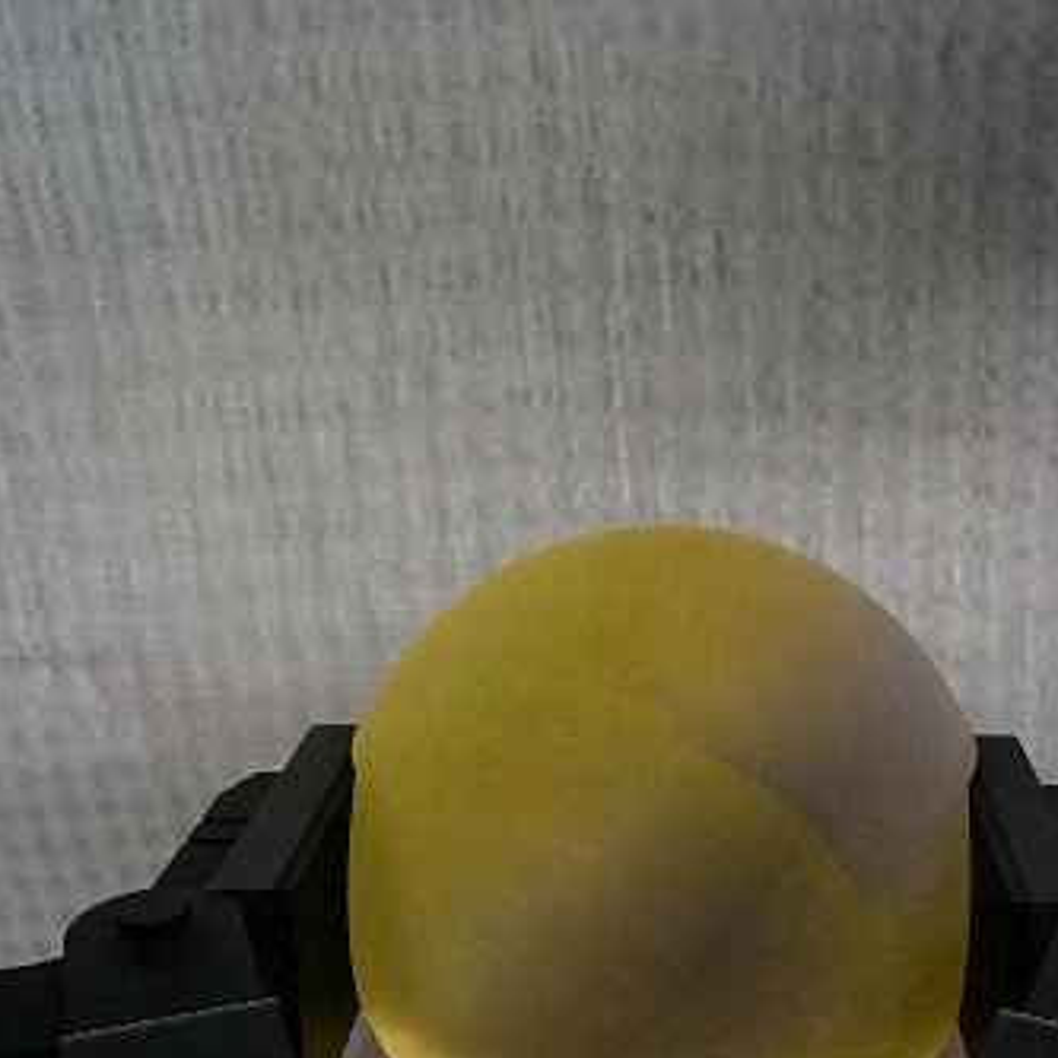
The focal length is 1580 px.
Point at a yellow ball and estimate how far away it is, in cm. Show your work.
Position in the image: (697, 757)
Endpoints: (349, 834), (969, 834)
Span in pixels = 969 - 349 = 620 px
Physical span ≈ 5.3 cm
Distance from the camera = focal length × physical span / span in pixels = 1580 × 5.3 / 620 = 13.5 cm
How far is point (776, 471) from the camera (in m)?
0.300
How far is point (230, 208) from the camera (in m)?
0.283
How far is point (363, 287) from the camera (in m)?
0.288
